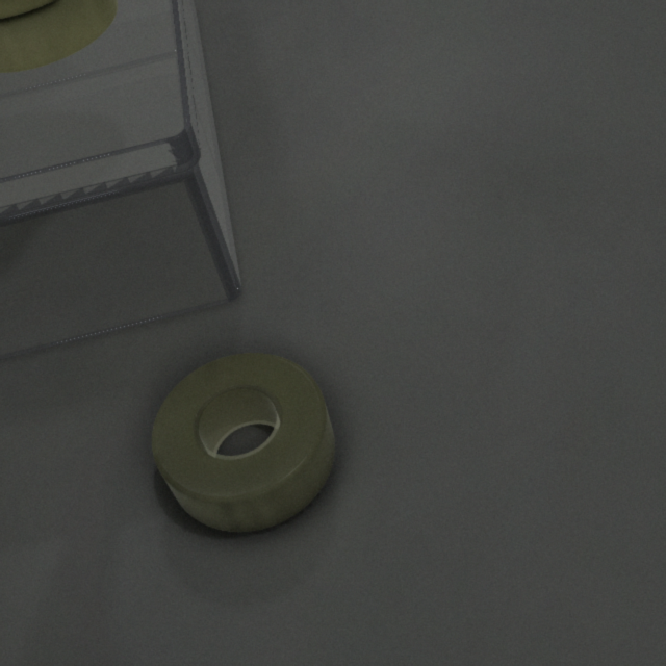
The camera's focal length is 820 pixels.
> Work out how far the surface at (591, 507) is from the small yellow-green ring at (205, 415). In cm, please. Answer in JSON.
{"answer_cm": 10.3}
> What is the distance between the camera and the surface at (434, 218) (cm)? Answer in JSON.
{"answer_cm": 28.2}
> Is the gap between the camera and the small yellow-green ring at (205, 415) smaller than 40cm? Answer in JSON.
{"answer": true}
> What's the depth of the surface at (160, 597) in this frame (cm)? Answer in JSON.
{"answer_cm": 20.8}
